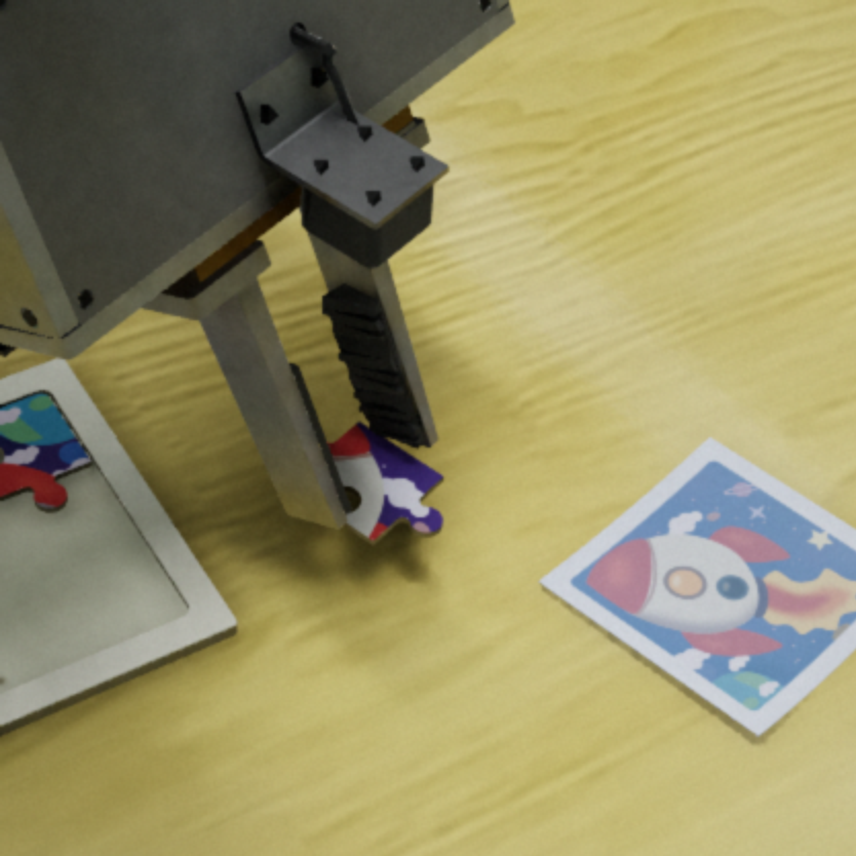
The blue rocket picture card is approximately 76 millimeters in width.
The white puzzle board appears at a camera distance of 610 millimeters.
